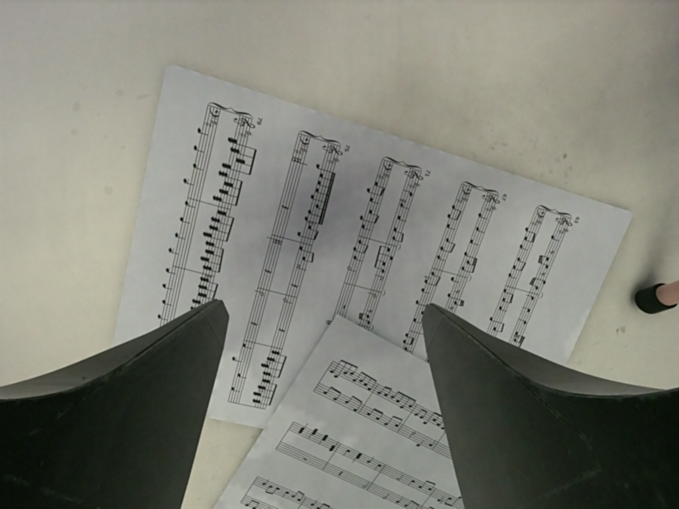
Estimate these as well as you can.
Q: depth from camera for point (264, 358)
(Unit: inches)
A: 10.2 inches
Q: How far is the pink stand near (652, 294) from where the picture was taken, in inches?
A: 10.0 inches
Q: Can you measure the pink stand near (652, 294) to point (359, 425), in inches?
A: 8.3 inches
